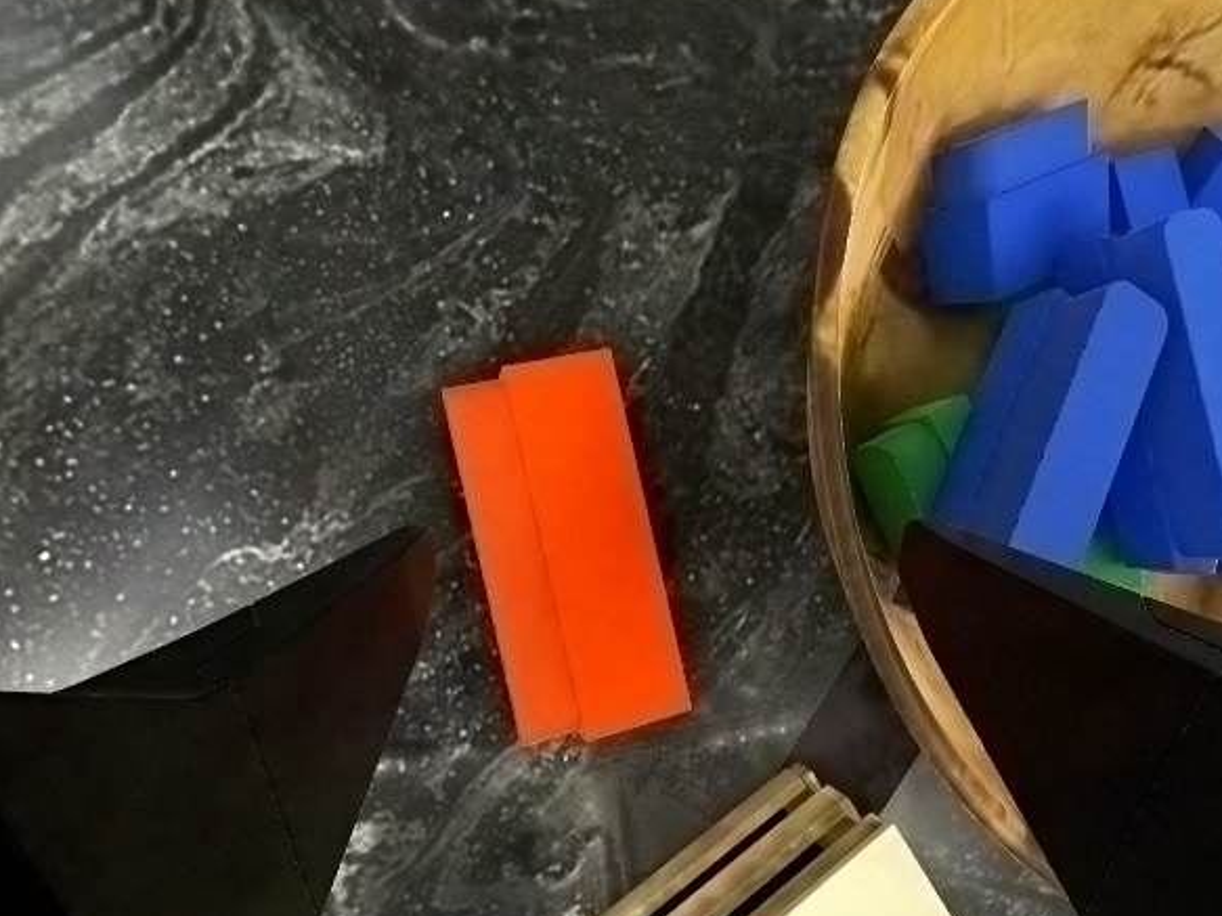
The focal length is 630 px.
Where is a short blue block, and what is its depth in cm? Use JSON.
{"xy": [992, 214], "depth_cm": 23.6}
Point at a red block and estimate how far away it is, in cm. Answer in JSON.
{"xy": [583, 537], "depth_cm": 21.0}
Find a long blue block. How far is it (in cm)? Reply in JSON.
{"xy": [1044, 432], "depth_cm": 20.2}
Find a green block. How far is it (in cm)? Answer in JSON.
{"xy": [904, 460], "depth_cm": 23.4}
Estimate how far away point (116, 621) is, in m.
0.209
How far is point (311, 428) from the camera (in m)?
0.225
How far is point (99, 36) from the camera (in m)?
0.217
